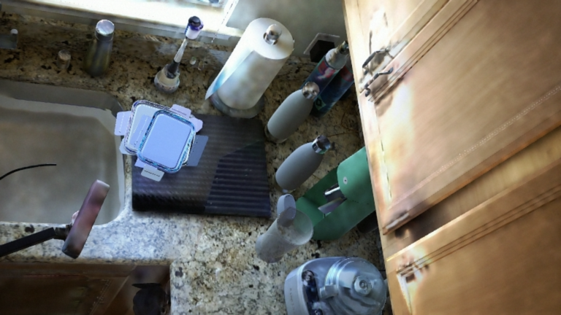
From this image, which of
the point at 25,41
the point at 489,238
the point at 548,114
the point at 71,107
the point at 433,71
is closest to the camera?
the point at 548,114

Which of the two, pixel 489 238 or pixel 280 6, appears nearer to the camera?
pixel 489 238

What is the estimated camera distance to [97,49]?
1.803 m

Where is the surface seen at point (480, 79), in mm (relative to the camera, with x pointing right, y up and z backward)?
(355, 138, -1181)

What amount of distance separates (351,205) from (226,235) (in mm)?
365

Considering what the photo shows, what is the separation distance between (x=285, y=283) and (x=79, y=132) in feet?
2.633

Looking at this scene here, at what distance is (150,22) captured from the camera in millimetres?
1820

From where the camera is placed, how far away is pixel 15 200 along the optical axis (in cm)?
190.5

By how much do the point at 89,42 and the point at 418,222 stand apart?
108.6 cm

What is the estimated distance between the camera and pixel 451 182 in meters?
1.219

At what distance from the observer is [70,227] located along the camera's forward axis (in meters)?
1.368

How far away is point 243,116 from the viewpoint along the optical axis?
2027 millimetres

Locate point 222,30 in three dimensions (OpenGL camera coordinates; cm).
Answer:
(-16.6, 36.1, -189.4)

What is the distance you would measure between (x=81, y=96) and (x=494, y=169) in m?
1.249

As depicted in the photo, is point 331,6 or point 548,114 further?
point 331,6

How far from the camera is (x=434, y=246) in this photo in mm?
1246

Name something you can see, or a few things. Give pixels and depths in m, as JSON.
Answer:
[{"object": "smaller container lid", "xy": [154, 146], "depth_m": 1.850}, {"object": "white paper towel roll", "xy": [250, 76], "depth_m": 1.867}, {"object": "translucent cup", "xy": [294, 232], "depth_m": 1.832}, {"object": "grey bottle", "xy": [297, 112], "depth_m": 1.882}, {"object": "black ribbed drying mat", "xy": [229, 175], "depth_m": 1.912}]

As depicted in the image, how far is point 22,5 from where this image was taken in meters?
1.726
